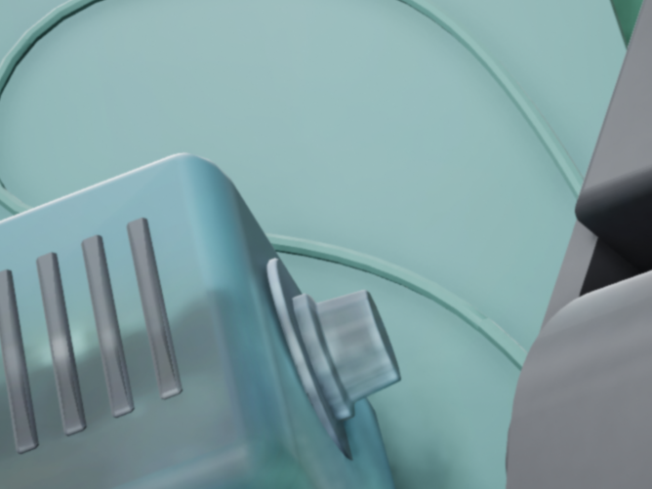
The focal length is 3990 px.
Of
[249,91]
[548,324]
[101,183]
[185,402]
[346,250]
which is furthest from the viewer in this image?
[249,91]

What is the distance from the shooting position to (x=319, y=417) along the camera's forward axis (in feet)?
2.897

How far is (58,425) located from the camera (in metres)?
0.854

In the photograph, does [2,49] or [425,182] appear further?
[2,49]

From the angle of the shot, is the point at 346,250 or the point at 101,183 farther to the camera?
the point at 346,250

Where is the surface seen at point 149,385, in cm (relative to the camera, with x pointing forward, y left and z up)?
(85.4, 3.8, -3.0)

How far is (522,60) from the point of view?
1.050m

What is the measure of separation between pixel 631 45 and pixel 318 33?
51.2 cm

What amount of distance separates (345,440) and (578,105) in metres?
0.163

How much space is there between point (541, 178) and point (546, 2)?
0.074m

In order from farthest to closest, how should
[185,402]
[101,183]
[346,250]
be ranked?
[346,250]
[101,183]
[185,402]

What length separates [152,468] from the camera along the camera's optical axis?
2.732ft

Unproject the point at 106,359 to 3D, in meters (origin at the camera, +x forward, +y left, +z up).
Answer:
(0.863, 0.047, -0.025)

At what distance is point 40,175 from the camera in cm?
108.5

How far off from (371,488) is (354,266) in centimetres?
10.9

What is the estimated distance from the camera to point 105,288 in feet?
2.896

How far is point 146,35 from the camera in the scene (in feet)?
3.669

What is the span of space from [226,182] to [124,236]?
0.102 feet

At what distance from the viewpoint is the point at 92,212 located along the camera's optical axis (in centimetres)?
90.8

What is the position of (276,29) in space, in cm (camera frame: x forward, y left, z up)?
(109.9, 1.4, 5.9)

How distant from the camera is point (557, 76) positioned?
104.0 cm

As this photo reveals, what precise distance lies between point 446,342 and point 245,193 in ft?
0.315

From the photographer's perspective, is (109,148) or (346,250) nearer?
(346,250)
